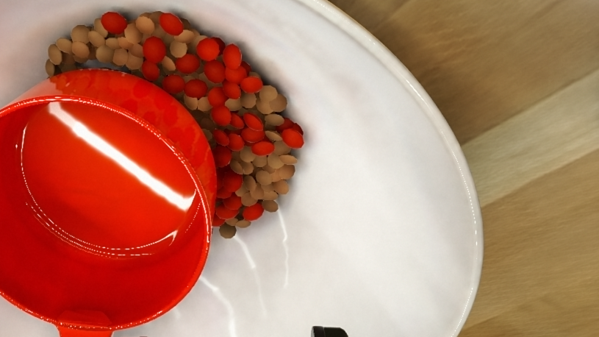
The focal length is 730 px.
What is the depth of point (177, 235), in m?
0.23
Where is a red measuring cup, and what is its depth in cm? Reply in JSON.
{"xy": [40, 207], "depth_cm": 23.7}
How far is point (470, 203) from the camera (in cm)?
15.6
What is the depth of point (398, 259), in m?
0.20
